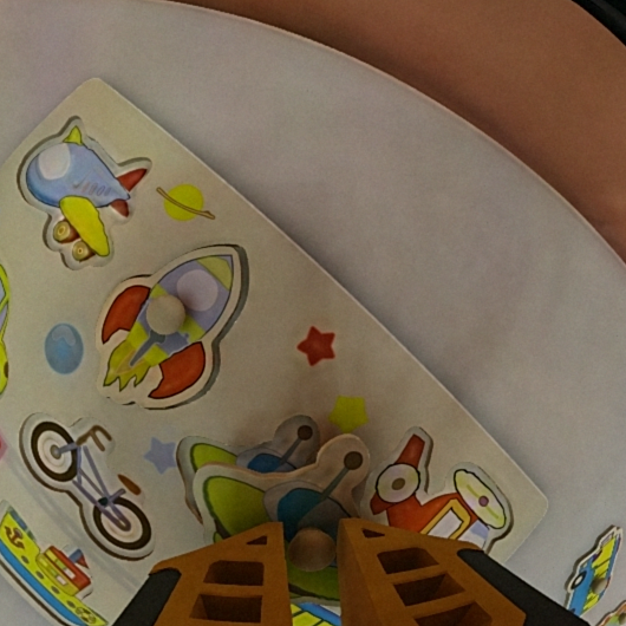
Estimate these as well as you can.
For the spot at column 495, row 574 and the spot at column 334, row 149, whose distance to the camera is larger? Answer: spot at column 334, row 149
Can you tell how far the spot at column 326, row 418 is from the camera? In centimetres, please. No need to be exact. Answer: 11
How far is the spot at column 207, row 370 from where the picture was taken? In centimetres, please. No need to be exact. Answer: 10
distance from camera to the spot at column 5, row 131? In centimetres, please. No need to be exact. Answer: 11
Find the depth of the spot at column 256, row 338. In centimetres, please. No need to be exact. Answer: 11
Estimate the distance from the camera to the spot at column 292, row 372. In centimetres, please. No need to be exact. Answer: 11
